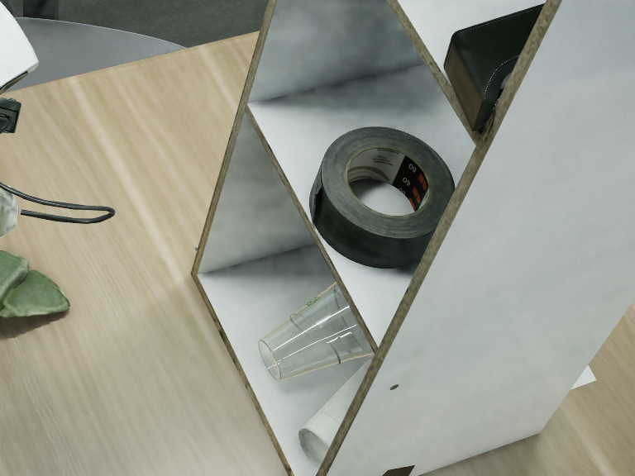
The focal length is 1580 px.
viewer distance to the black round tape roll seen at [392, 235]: 140 cm
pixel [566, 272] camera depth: 140 cm
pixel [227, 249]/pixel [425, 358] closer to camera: pixel [425, 358]
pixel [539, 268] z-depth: 136 cm
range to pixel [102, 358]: 168 cm
